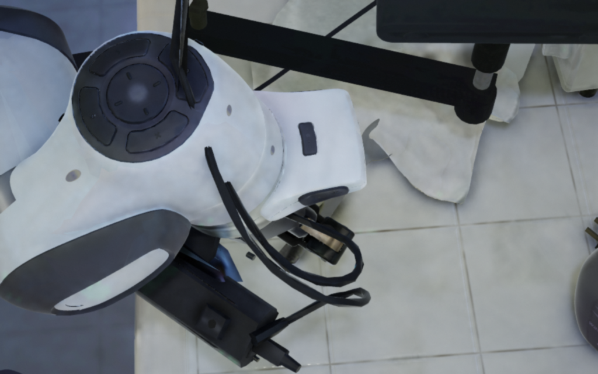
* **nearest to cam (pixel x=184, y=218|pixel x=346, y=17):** pixel x=184, y=218
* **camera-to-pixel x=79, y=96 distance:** 56.3 cm
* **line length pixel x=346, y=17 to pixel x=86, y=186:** 51.5 cm
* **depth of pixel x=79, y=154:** 56.4 cm
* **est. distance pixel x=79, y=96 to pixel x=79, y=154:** 2.9 cm
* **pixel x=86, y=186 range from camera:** 57.1 cm
